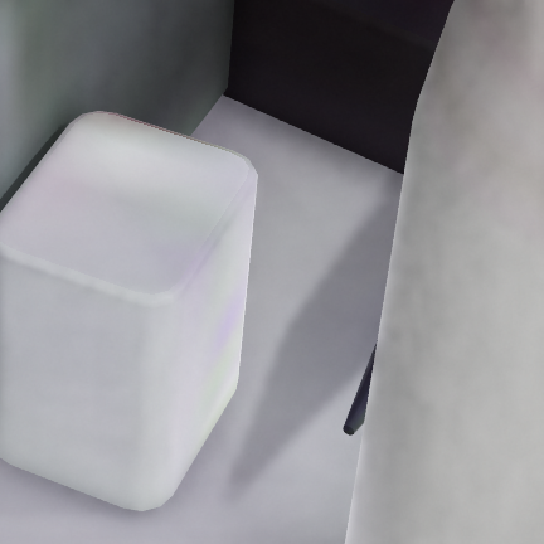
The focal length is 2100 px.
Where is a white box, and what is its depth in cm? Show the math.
Position in the image: (111, 310)
Edge pixels: (94, 497), (130, 117)
Size in pixels = √((130 − 94)² + (497 − 117)²) = 382 px
True size ≈ 6.2 cm
Distance from the camera = focal length × true size / size in pixels = 2100 × 6.2 / 382 = 34.1 cm
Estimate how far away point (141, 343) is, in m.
0.313
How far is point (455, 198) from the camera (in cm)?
23.0
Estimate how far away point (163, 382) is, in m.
0.320
